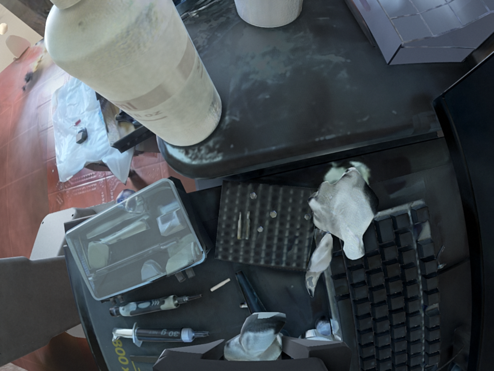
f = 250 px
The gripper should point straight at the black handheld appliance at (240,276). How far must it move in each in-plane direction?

0.010 meters to the left, 0.032 meters up.

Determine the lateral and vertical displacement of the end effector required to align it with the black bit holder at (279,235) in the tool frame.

0.029 meters to the right, 0.075 meters up.

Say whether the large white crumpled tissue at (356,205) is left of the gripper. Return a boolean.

False

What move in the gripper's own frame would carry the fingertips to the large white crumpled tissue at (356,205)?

0.099 meters to the right, 0.103 meters up, 0.054 meters forward.

